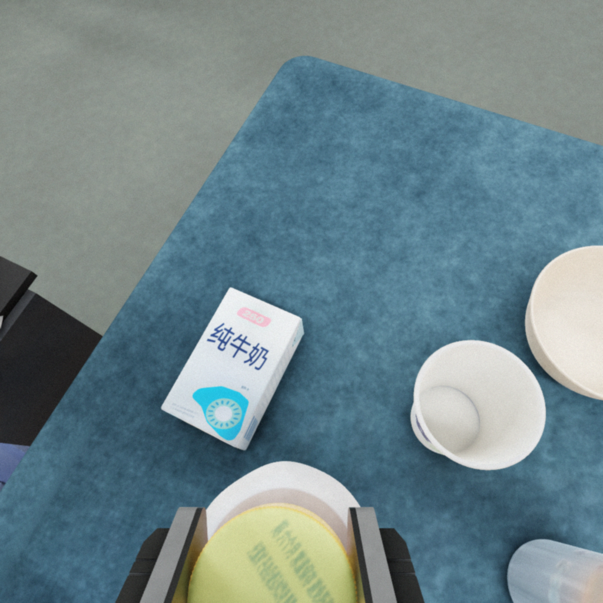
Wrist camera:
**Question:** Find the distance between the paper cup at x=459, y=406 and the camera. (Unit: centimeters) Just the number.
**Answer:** 35

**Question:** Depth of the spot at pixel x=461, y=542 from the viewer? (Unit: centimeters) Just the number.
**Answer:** 32

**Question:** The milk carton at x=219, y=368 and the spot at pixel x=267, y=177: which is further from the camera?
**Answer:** spot at pixel x=267, y=177

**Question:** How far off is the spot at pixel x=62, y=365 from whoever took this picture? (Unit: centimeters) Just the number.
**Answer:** 49

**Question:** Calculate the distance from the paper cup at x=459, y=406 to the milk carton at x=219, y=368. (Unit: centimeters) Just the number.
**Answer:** 19

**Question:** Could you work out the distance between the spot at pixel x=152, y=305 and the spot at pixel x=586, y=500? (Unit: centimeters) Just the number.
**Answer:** 38

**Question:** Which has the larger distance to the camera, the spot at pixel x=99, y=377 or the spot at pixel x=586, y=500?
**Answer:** spot at pixel x=99, y=377

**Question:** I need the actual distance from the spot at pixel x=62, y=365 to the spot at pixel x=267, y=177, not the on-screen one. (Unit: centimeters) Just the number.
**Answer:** 30

